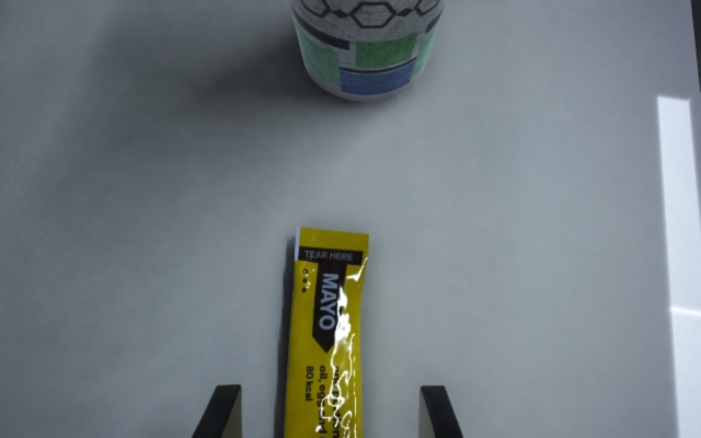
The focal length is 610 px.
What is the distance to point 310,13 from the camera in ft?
0.79

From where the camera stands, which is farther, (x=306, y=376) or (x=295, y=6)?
(x=295, y=6)

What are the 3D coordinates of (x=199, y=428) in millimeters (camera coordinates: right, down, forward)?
(-37, 52, 150)

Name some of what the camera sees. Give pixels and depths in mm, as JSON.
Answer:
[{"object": "yellow packet", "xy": [340, 265], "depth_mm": 240}]

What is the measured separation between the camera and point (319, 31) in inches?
9.73

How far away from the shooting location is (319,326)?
8.90 inches

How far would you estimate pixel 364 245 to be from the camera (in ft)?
0.81

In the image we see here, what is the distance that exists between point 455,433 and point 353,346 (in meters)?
0.08

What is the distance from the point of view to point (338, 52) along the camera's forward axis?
25.3cm

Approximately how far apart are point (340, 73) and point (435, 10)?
0.163 ft

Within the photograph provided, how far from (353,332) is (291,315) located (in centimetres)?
2.4

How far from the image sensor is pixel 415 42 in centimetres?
25.4

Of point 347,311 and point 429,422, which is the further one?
point 347,311

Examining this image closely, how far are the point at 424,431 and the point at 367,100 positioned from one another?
0.543 feet

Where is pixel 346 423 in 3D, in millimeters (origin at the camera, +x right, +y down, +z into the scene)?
(-1, 72, 212)

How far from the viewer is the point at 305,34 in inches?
10.21

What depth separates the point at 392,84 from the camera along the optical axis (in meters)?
0.28

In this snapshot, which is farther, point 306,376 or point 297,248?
point 297,248
